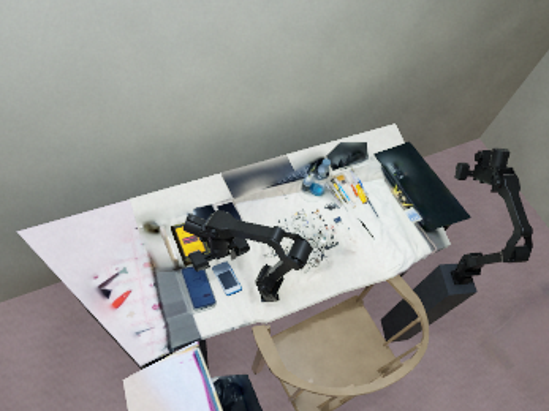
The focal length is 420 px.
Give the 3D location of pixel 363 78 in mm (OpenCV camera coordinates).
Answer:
(420, -565, 1969)

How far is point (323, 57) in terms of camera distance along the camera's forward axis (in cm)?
175.9

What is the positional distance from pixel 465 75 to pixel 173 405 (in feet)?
7.292

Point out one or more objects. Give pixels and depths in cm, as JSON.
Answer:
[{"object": "black angular sheet", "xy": [342, 149], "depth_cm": 187.5}, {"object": "blue phone", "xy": [200, 286], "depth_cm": 146.4}, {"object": "tan chair", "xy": [339, 370], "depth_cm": 164.8}, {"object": "pink patterned cloth", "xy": [81, 244], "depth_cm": 152.7}]

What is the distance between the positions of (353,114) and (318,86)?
1.173 feet

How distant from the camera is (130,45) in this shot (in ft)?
4.549

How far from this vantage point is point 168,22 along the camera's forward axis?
1380 millimetres

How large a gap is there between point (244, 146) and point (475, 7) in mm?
1216

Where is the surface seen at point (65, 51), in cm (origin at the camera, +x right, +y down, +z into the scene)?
(-53.7, -39.4, 132.5)

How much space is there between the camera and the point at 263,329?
144.9 centimetres

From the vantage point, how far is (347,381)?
5.330 ft

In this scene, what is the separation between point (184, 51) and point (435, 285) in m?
1.269

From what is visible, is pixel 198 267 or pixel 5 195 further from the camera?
pixel 5 195

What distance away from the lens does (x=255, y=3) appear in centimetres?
144.7

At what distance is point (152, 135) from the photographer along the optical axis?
1699mm

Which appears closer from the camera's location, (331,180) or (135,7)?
(135,7)

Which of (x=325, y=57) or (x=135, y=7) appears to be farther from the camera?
(x=325, y=57)

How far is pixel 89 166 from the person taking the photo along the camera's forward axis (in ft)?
5.546
